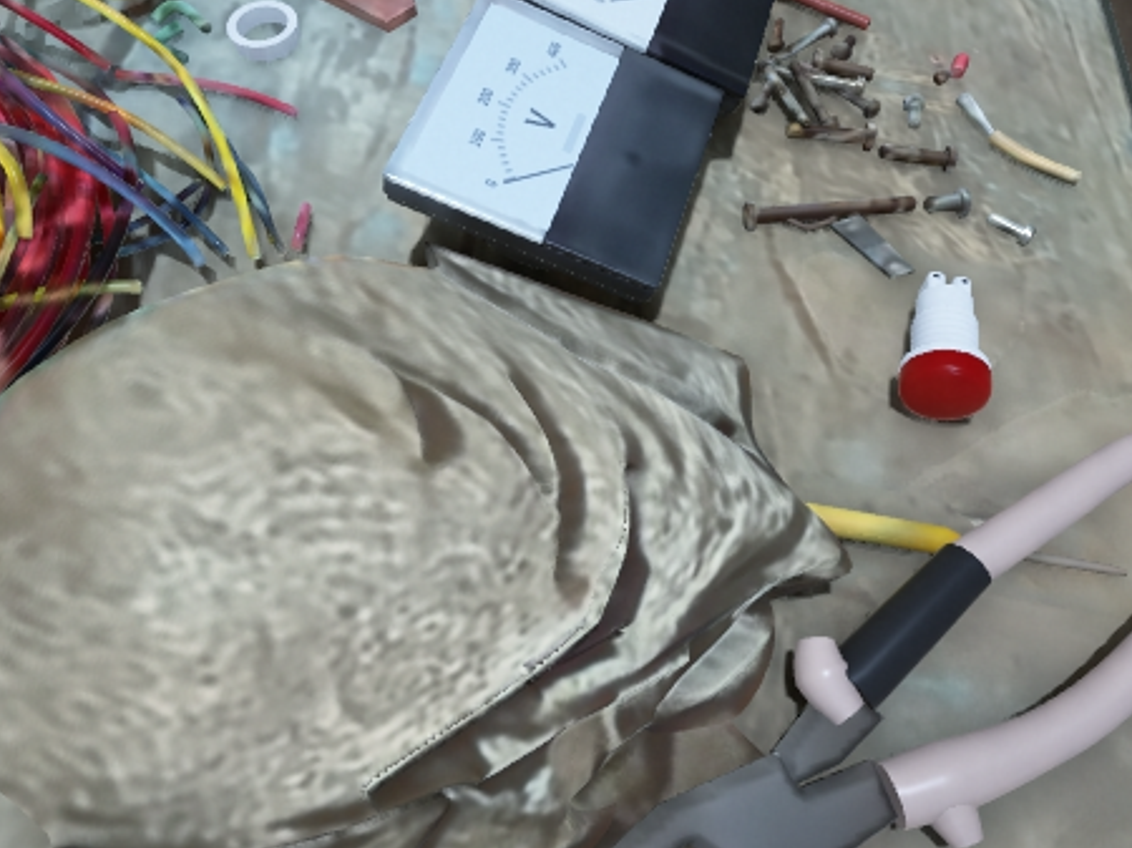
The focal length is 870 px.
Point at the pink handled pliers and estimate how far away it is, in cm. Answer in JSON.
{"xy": [791, 839], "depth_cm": 21.1}
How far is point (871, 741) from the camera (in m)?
0.235
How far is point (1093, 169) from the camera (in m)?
0.335
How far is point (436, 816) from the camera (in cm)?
20.2
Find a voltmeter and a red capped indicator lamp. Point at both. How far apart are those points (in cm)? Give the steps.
Voltmeter: pixel (587, 197), depth ≈ 27.0 cm
Red capped indicator lamp: pixel (954, 383), depth ≈ 26.2 cm
Difference in the image plane ≈ 12.5 cm
Depth difference = 27.0 - 26.2 = 0.8 cm
Distance = √(difference in the image plane² + depth difference²) = √(12.5² + 0.8²) = 12.5 cm
